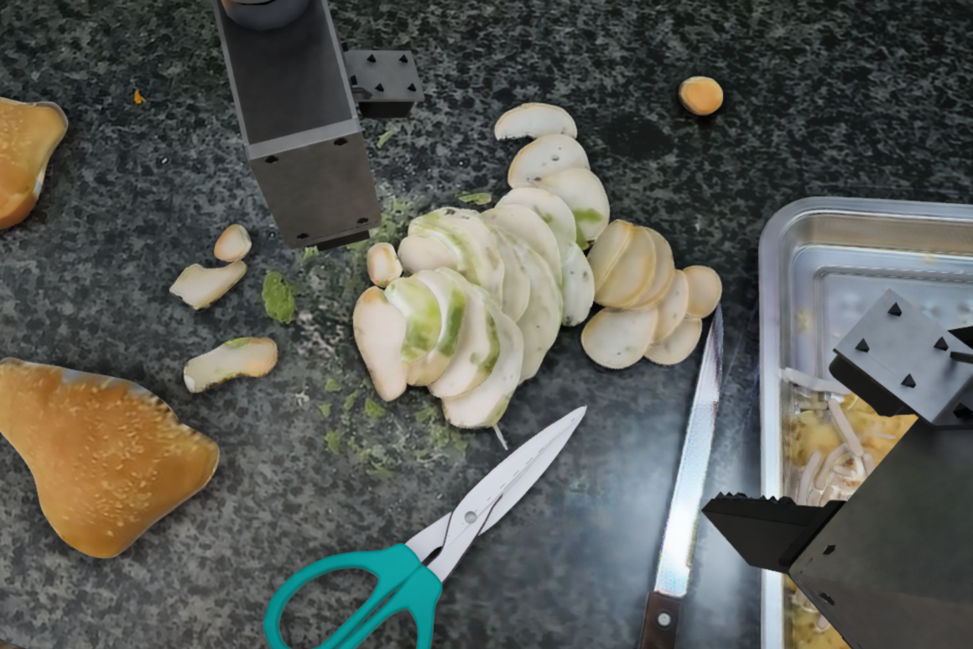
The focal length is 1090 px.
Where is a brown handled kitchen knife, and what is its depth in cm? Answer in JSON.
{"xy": [709, 386], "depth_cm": 63.6}
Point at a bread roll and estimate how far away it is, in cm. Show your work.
Position in the image: (80, 466)
Edges: (37, 363), (160, 518)
Span in the image = sqrt((160 - 37)**2 + (518 - 363)**2) = 198 px
Actual span ~ 11.3 cm
Depth = focal length * actual span / span in the image = 1090 * 11.3 / 198 = 62.2 cm
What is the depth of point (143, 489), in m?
0.593
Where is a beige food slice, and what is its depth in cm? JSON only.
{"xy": [613, 237], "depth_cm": 66.7}
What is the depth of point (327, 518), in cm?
62.8
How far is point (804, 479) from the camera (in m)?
0.604
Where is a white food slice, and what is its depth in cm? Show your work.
Position in the image: (553, 119)
Edges: (496, 122), (573, 120)
Span in the image = sqrt((573 - 496)**2 + (122 - 120)**2) = 77 px
Actual span ~ 5.0 cm
Depth = focal length * actual span / span in the image = 1090 * 5.0 / 77 = 70.8 cm
